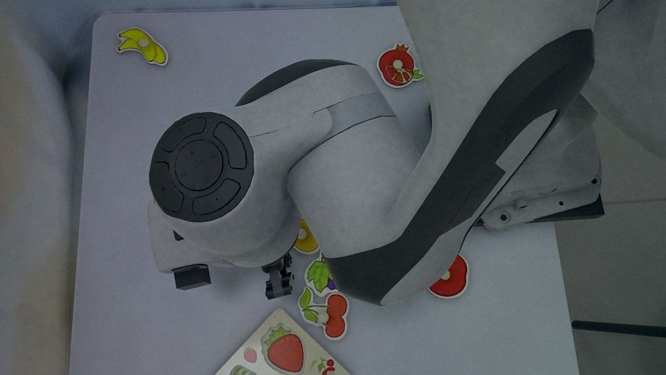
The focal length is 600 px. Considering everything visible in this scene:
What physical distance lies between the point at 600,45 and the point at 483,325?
1.344ft

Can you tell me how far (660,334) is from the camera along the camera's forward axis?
119.0cm

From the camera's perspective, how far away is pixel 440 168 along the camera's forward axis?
11.97 inches

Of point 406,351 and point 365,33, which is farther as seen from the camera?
point 365,33

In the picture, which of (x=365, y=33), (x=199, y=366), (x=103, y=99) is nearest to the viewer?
(x=199, y=366)

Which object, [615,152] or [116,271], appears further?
[615,152]

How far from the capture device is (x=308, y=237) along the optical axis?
2.463 feet

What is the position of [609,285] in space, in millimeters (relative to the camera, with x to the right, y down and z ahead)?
(700, 247, 1523)

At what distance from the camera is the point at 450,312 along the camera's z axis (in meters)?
0.738

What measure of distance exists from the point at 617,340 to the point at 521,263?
900mm

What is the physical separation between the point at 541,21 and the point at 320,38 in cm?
62.7

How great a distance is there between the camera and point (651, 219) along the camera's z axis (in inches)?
62.36

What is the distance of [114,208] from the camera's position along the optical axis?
75.0cm

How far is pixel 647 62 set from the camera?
1.314 ft

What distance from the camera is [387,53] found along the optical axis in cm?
83.6

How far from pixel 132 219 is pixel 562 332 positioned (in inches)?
21.57

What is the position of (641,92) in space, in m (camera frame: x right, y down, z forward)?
(0.214, -0.066, 0.419)

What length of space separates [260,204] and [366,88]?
0.112m

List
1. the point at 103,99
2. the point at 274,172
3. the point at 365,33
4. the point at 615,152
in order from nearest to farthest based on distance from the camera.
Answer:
the point at 274,172
the point at 103,99
the point at 365,33
the point at 615,152

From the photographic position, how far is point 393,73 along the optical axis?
0.827m

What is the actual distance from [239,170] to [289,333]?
396 mm

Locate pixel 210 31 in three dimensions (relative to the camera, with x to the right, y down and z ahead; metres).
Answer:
(-0.169, -0.215, 0.833)

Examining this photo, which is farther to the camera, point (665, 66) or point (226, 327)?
point (226, 327)
